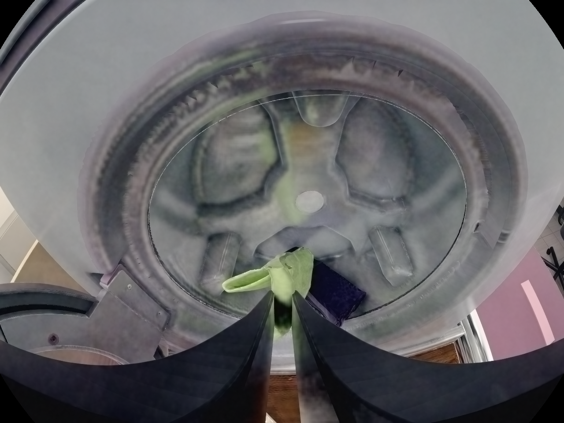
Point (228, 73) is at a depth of 6.4 cm.
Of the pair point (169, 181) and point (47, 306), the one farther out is point (169, 181).
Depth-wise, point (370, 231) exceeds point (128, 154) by 15.6 cm.
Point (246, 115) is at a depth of 16.6 cm.
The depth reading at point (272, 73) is 6.7 cm.
